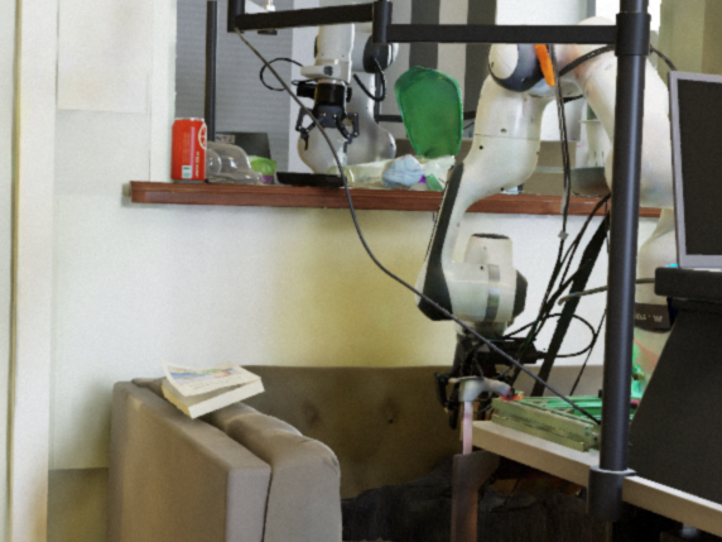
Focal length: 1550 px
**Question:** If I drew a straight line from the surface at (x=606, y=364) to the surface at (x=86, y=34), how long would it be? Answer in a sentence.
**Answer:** My estimate is 1.37 metres.

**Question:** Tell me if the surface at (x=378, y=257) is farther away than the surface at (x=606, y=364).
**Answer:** yes

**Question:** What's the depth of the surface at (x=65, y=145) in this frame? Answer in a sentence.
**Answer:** The surface at (x=65, y=145) sits about 2.84 metres away.

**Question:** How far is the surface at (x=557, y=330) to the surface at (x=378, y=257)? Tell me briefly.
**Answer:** roughly 0.81 metres

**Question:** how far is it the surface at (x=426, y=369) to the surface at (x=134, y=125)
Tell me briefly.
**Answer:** Straight line: 0.72 metres.

